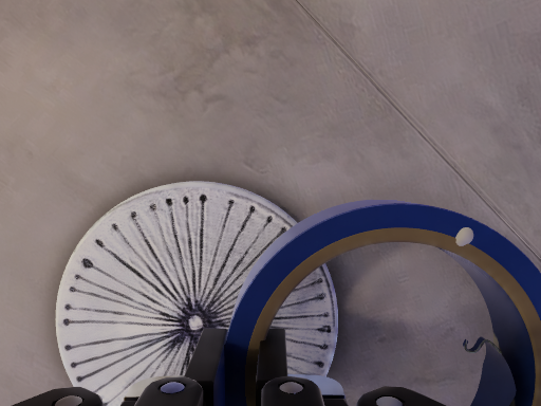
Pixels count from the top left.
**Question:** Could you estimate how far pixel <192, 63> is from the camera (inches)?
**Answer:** ~6.8 in.

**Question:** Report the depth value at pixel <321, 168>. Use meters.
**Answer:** ~0.177 m.

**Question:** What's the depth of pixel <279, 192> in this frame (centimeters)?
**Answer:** ~17.8 cm.

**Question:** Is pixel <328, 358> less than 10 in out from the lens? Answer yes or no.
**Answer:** Yes.

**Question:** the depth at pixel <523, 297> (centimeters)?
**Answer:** ~12.6 cm.

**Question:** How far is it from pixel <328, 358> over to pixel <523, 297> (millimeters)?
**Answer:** ~75 mm.

